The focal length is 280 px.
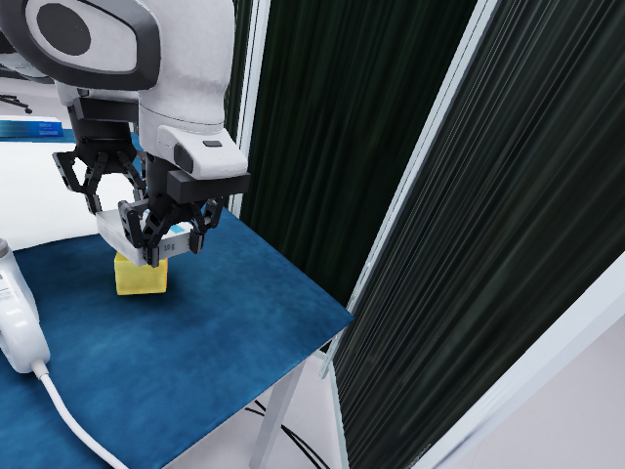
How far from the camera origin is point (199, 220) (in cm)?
40.4

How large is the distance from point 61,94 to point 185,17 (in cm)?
29.2

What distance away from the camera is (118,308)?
17.51 inches

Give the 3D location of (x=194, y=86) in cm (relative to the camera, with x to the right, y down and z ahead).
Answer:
(-11.6, -14.5, 27.5)

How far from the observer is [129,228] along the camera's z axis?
334 mm

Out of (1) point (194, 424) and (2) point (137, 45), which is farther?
(1) point (194, 424)

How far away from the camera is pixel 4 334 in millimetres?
291

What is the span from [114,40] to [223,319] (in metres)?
0.392

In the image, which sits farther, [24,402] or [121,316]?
[121,316]

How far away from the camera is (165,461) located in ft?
0.987

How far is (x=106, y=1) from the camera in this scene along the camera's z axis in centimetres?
21.4

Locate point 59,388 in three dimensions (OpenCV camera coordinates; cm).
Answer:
(-30.1, 18.3, 33.3)

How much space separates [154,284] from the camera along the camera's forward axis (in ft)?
1.568

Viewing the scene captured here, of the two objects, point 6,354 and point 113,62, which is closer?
point 113,62

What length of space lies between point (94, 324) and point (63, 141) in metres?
0.834

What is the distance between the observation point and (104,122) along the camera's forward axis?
418 millimetres

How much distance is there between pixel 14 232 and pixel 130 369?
38.9 cm
